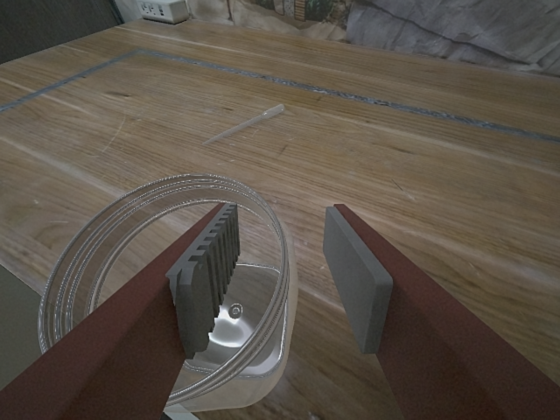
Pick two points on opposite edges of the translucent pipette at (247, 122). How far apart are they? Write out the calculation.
Physical size ≈ 15.1 cm
Edge pixels: (202, 144), (284, 106)
Apparent size = sqrt((284 - 202)^2 + (144 - 106)^2) = 90 px
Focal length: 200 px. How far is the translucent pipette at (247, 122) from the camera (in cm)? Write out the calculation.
Depth = focal length * physical size / apparent size = 200 * 15.1 / 90 = 33.6 cm
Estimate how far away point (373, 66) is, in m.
0.463
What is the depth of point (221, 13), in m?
0.625
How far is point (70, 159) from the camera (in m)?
0.288
